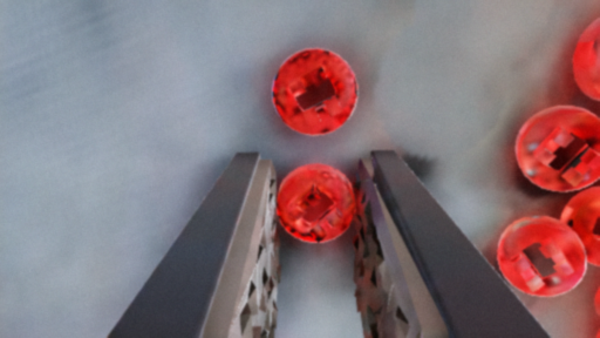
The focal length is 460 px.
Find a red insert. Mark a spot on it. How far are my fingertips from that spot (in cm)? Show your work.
Where the fingertips would meet: pixel (315, 223), depth ≈ 8.1 cm
Red insert: pixel (291, 205), depth ≈ 7.3 cm
Forward = object depth - fingertip depth = 7.3 - 8.1 = -0.8 cm
Right of the fingertips ≈ -0.4 cm
Down from the fingertips ≈ -0.4 cm
Distance = sqrt(forward^2 + right^2 + down^2) = sqrt((-0.8)^2 + (-0.4)^2 + (-0.4)^2) = 1.0 cm
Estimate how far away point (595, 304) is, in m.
0.084
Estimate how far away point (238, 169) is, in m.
0.069
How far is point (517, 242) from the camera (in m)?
0.076
